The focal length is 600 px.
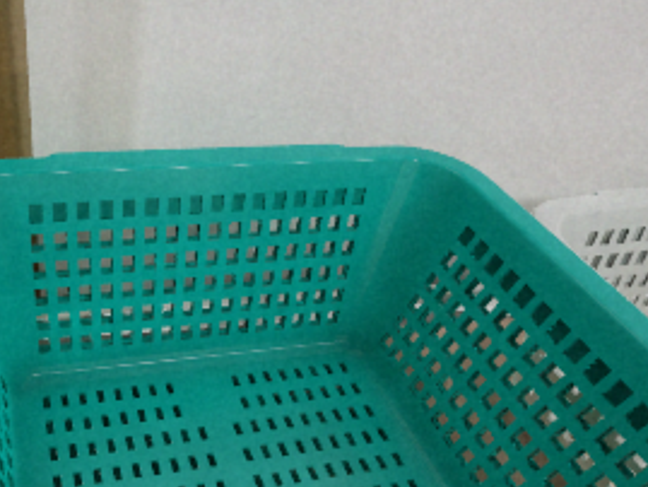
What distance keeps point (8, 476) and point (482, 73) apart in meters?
0.39

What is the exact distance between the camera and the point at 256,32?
0.38m

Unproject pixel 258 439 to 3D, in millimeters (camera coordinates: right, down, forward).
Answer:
(-32, 95, 286)

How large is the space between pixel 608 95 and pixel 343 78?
20.1 centimetres

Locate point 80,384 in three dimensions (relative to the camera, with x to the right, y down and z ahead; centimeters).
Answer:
(-12.2, 7.0, 28.0)

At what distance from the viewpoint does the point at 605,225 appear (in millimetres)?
367

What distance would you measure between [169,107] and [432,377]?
220 mm

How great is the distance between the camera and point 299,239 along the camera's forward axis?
1.044 ft

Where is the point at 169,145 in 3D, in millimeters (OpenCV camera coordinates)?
(-102, -62, 395)

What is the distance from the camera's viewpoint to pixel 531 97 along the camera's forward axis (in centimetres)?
49.0

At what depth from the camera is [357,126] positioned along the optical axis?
0.45m

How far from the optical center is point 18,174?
0.779 ft

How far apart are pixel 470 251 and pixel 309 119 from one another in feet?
0.53

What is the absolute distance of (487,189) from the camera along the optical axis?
318mm

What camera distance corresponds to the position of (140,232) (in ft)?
0.90

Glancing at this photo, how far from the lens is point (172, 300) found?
0.972 ft
